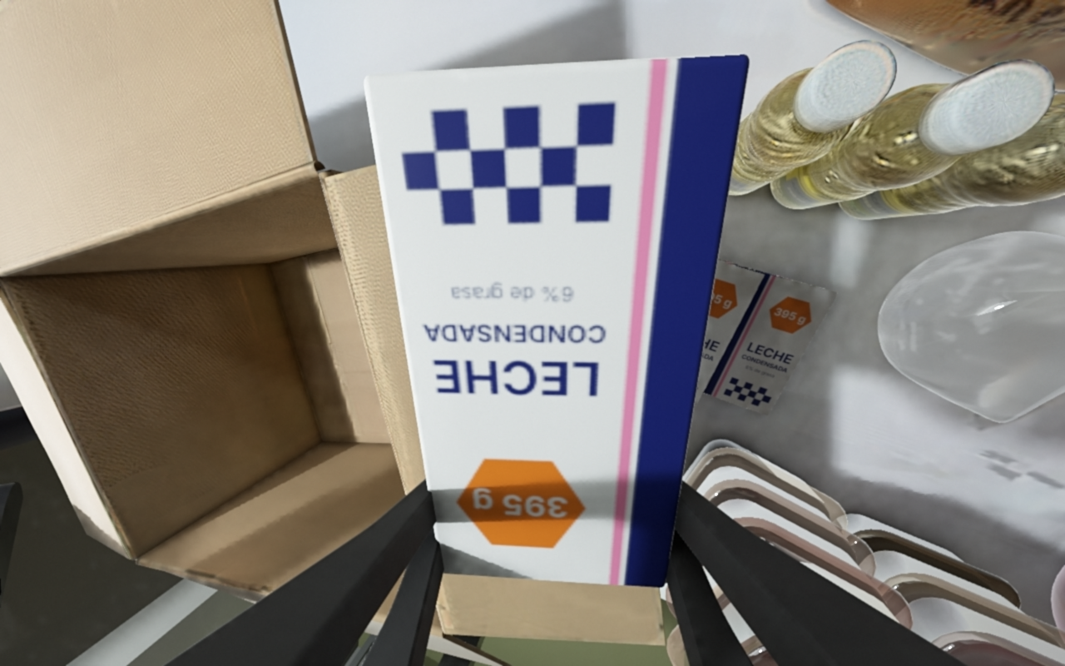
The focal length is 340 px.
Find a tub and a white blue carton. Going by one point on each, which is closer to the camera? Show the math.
Tub: at (976, 598), depth: about 24.9 cm
White blue carton: at (532, 306), depth: about 6.6 cm
Compare the depths: 6.6 < 24.9
Answer: white blue carton
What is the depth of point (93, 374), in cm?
32.3
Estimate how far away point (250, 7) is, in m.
0.155
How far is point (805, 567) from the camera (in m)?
0.055
